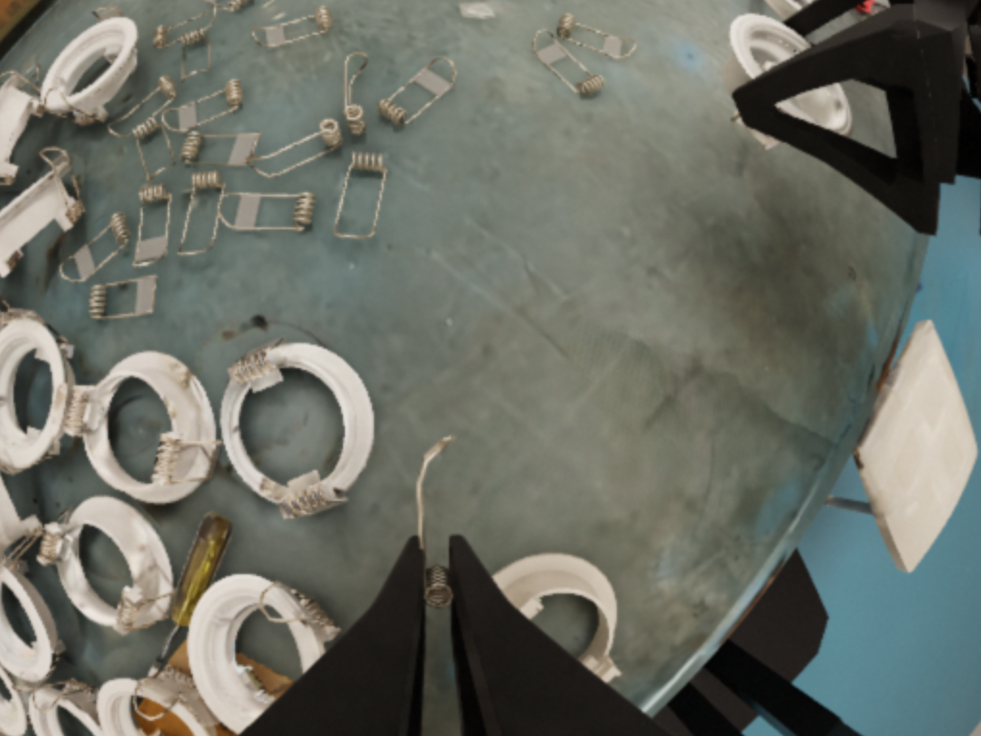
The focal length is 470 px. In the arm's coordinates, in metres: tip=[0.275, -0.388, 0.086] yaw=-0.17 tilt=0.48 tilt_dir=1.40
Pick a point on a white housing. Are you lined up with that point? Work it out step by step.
White housing: at (2, 351)
Where the gripper would land: (433, 505)
Offset right in the image ~ -0.189 m
Offset up in the image ~ 0.059 m
Image right, in the arm's axes = (cos(yaw), sin(yaw)) = (cos(-0.17), sin(-0.17)) = (0.986, -0.169)
Image up, in the arm's axes = (-sin(yaw), cos(yaw)) = (0.169, 0.986)
Move = offset right * image right + offset up * image up = -0.189 * (0.986, -0.169) + 0.059 * (0.169, 0.986) = (-0.176, 0.090) m
Target = tip + move = (0.275, -0.388) + (-0.176, 0.090) = (0.099, -0.298) m
Length of the move = sqrt((-0.176)**2 + 0.090**2) = 0.198 m
Lined up (within 0.02 m)? 0.198 >= 0.02, so no
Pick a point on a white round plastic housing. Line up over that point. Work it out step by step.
White round plastic housing: at (525, 578)
Where the gripper would land: (433, 505)
Offset right in the image ~ 0.033 m
Offset up in the image ~ -0.029 m
Image right, in the arm's axes = (cos(yaw), sin(yaw)) = (cos(-0.17), sin(-0.17)) = (0.986, -0.169)
Image up, in the arm's axes = (-sin(yaw), cos(yaw)) = (0.169, 0.986)
Move = offset right * image right + offset up * image up = 0.033 * (0.986, -0.169) + (-0.029) * (0.169, 0.986) = (0.028, -0.034) m
Target = tip + move = (0.275, -0.388) + (0.028, -0.034) = (0.303, -0.422) m
Length of the move = sqrt(0.028**2 + (-0.034)**2) = 0.044 m
Lined up before the move (within 0.02 m)? 0.044 >= 0.02, so no
